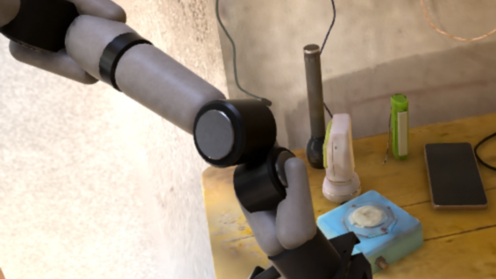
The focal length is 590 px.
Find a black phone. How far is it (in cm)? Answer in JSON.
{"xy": [443, 159], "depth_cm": 92.7}
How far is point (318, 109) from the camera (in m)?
0.921
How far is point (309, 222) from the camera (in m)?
0.548
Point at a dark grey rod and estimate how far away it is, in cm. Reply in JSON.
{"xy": [315, 82], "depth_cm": 90.0}
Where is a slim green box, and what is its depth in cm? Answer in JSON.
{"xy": [400, 118], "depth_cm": 91.6}
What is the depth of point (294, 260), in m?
0.544
